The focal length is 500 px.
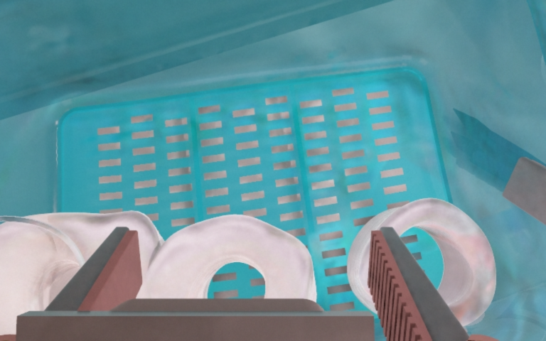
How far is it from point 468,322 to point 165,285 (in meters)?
0.142

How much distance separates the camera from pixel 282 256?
9.09 inches

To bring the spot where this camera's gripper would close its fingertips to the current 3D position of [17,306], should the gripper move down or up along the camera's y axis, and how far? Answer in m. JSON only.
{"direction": "down", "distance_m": 0.034}

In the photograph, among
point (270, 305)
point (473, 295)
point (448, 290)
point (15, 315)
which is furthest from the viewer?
point (448, 290)

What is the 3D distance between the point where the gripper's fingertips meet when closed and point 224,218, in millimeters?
65

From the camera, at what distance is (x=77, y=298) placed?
0.119 m

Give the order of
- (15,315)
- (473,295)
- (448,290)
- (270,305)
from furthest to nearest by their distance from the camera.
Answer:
1. (448,290)
2. (473,295)
3. (15,315)
4. (270,305)

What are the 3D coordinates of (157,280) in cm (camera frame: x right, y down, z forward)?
(-5.1, 4.9, 22.2)

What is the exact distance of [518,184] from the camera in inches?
8.85

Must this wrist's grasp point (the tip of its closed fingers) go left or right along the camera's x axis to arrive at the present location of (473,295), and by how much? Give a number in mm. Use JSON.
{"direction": "right", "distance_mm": 102}

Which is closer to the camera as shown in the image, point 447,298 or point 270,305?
point 270,305

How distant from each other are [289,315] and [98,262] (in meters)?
0.109

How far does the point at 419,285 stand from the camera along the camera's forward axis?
12.4 cm

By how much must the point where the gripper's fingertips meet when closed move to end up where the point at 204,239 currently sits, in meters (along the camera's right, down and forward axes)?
(-0.025, 0.007, 0.058)

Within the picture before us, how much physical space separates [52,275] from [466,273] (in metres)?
0.202

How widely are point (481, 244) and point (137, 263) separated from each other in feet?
0.563

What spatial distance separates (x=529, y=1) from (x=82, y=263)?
0.232m

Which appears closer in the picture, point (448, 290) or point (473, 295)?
point (473, 295)

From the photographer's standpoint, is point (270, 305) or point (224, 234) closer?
point (270, 305)

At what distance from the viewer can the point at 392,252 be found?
142 millimetres

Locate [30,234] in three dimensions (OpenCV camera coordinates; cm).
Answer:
(-10.6, 2.8, 21.9)

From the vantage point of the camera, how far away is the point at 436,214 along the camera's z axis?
0.251m

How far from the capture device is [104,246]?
0.144 meters

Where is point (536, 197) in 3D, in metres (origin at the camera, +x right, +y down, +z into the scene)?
(0.114, 0.012, 0.216)

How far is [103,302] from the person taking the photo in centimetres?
12.5

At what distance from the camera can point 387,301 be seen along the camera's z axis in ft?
0.437

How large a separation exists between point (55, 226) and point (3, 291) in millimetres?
35
